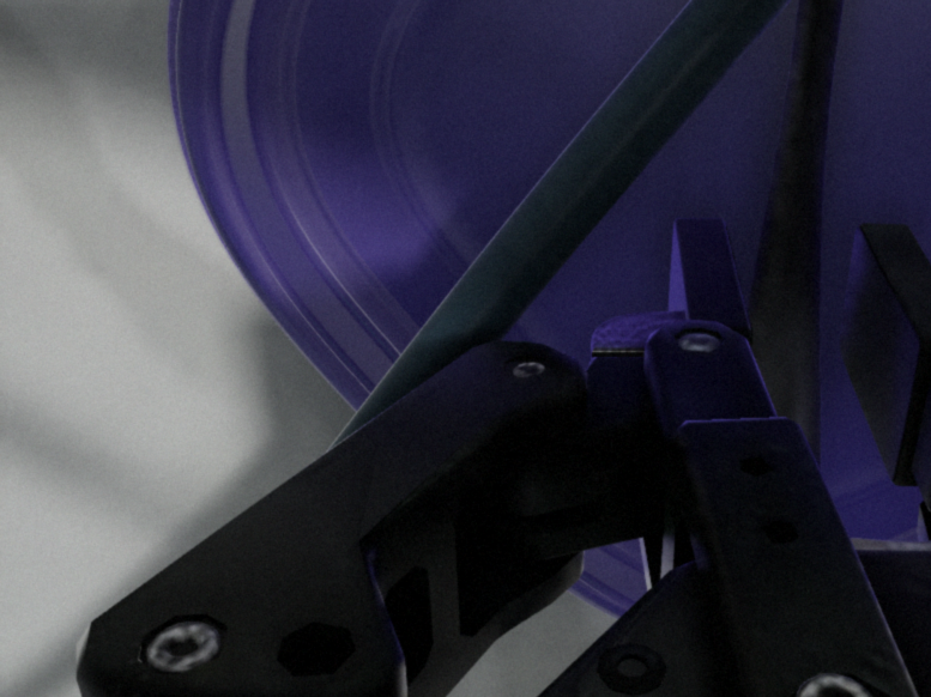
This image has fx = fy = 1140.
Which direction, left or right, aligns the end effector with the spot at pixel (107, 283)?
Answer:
Left.
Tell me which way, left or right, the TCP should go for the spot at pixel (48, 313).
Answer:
Left.
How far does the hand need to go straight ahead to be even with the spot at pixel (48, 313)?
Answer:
Roughly 1.0 centimeters.
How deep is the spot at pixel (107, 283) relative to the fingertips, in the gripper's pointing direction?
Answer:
Roughly 1.0 centimeters.
